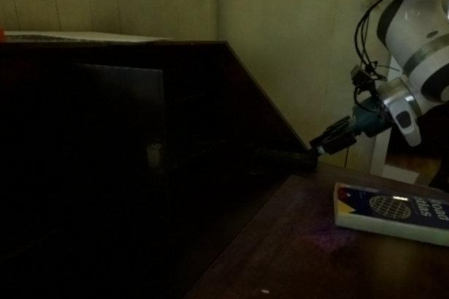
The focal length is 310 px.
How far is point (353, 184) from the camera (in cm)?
64.0
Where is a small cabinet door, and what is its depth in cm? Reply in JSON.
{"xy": [124, 103], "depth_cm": 40.3}
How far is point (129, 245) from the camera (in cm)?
42.3
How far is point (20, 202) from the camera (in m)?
0.491
